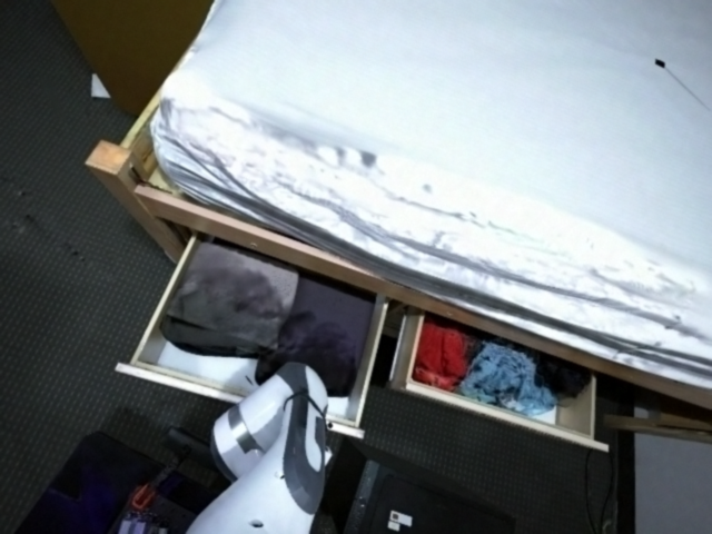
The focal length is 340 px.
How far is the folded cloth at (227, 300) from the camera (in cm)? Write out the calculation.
Physical span ≈ 31.4 cm
Endpoints: (175, 288), (289, 316)
Apparent span = √((289 - 175)² + (316 - 288)²) = 117 px
Depth = focal length × physical span / apparent span = 340 × 31.4 / 117 = 91.2 cm
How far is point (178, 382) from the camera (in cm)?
81.5
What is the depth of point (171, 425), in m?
1.36
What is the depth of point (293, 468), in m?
0.34
